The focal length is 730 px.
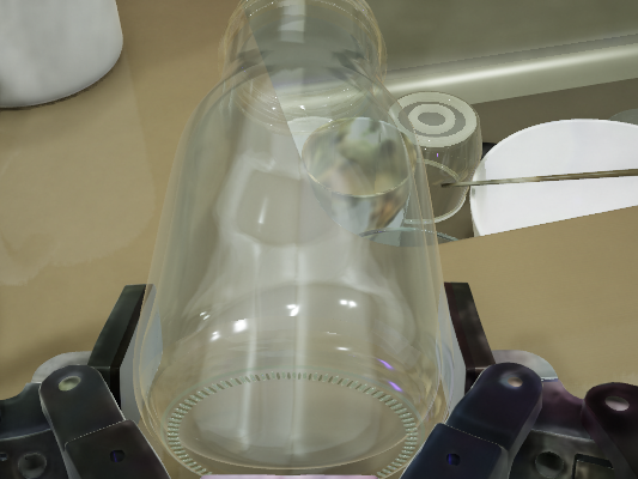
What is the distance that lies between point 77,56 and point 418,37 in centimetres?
42.0

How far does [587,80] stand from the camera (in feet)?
2.274

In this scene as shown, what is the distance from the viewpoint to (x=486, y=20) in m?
0.662

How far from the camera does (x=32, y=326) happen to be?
0.225 metres

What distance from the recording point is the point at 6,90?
0.289 m

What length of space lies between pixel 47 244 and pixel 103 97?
0.083 meters

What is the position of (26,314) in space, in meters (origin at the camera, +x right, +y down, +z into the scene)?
(-0.092, 0.023, 0.228)

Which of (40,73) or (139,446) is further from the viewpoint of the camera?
(40,73)

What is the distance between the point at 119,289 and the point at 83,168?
6.3cm

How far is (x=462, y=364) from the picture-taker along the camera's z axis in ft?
0.497

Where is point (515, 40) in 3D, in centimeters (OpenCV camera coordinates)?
(18.4, -18.7, 68.4)

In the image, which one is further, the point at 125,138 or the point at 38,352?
the point at 125,138

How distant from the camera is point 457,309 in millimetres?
168

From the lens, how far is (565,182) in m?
0.516

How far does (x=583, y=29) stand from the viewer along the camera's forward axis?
697 millimetres

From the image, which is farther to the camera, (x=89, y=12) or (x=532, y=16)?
(x=532, y=16)

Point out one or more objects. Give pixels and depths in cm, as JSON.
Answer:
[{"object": "chopstick", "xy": [596, 175], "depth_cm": 44.9}]

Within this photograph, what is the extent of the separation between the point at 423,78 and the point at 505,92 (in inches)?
3.07
